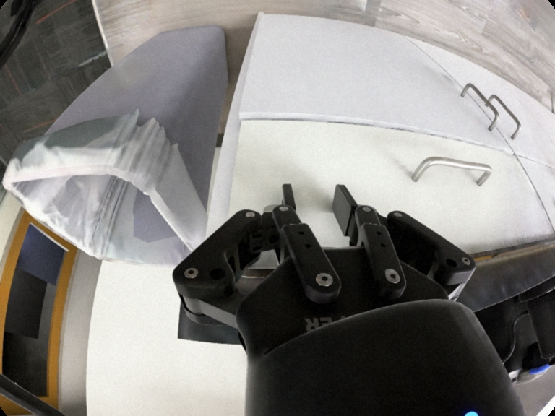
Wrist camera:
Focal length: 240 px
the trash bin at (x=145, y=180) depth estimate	24.1 centimeters
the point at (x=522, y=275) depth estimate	13.0 centimeters
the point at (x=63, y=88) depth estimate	72.8 centimeters
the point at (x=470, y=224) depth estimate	17.2 centimeters
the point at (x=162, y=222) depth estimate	56.8 centimeters
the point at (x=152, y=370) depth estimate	55.5 centimeters
